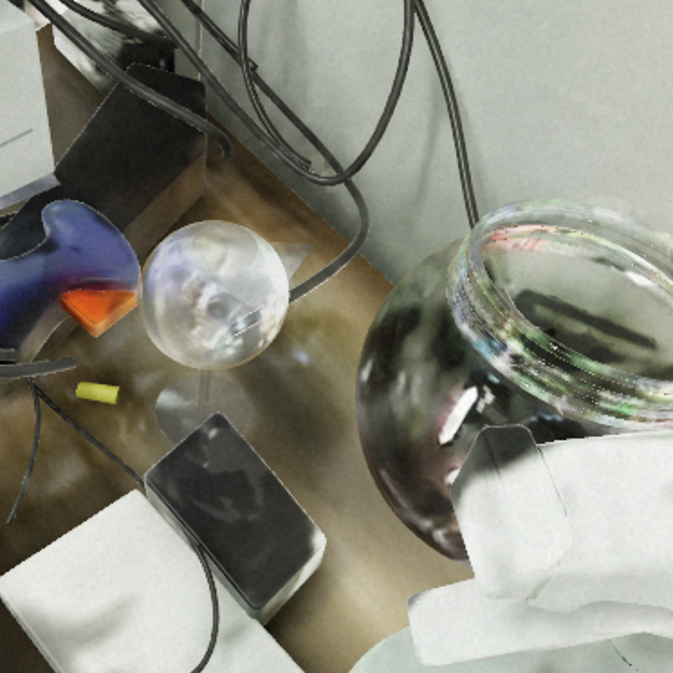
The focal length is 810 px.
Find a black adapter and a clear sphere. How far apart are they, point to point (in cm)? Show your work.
Black adapter: pixel (235, 545), depth ≈ 35.8 cm
Clear sphere: pixel (228, 322), depth ≈ 34.5 cm
Offset in the image plane ≈ 9.7 cm
Depth offset = 35.8 − 34.5 = 1.3 cm
Distance = √(offset in the image plane² + depth offset²) = √(9.7² + 1.3²) = 9.8 cm
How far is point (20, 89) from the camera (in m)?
0.410
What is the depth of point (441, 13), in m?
0.455
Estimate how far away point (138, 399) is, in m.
0.451
